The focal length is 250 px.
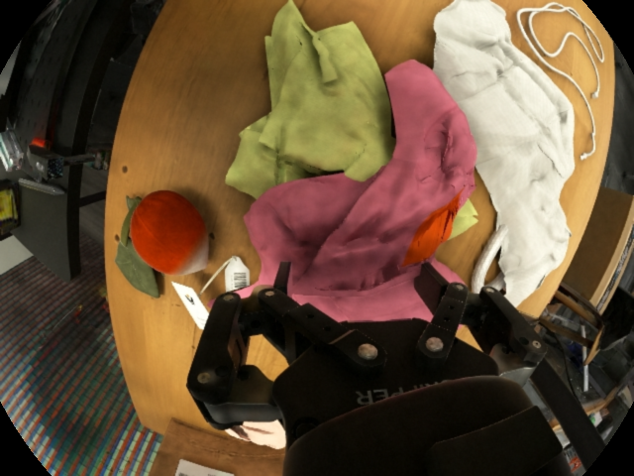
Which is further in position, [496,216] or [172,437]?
[172,437]

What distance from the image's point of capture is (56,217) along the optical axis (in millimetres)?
172

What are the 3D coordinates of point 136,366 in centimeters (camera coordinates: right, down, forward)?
(-29.9, 21.2, 28.9)

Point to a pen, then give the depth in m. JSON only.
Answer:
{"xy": [52, 188], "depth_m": 0.151}

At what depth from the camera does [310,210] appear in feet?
0.48

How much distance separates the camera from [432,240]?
0.493 feet

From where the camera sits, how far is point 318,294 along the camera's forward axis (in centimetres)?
17.1

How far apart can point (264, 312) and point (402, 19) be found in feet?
0.81

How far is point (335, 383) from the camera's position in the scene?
2.65 inches

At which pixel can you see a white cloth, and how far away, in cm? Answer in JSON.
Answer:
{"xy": [495, 98], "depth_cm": 13.4}

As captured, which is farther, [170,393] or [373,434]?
[170,393]

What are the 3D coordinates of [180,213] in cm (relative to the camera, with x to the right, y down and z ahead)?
(-10.1, -1.8, 16.2)

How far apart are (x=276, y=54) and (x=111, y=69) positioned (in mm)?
710

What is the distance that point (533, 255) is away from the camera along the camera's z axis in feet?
0.57

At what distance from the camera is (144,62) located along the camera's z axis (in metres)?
0.15

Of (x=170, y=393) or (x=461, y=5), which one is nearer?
(x=461, y=5)

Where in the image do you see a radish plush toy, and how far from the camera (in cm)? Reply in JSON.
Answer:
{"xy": [183, 250], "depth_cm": 16.3}

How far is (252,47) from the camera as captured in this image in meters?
0.15

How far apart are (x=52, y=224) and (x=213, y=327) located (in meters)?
0.30

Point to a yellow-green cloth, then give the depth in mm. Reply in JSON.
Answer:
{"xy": [324, 69], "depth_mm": 134}

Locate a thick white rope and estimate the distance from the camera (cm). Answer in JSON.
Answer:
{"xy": [494, 243], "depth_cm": 19.8}

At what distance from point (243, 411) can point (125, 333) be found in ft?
1.10
